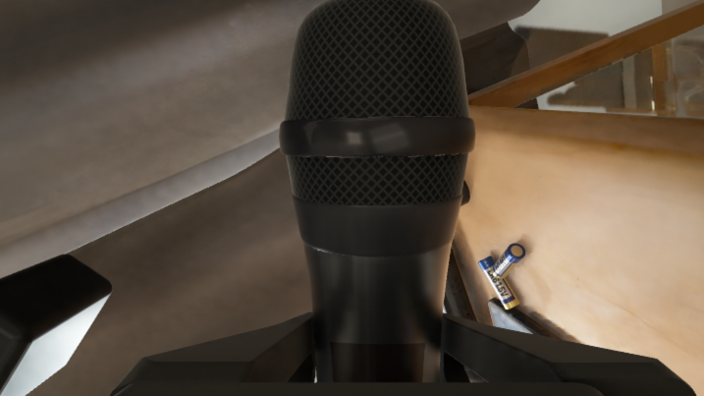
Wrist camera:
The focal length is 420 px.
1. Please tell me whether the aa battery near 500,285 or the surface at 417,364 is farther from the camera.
the aa battery near 500,285
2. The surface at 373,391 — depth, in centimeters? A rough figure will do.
about 6 cm
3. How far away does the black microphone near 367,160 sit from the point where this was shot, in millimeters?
about 90 mm
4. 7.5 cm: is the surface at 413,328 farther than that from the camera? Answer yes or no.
yes
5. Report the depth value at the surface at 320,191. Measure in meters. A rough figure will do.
about 0.10 m
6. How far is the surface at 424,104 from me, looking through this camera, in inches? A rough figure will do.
about 4 in
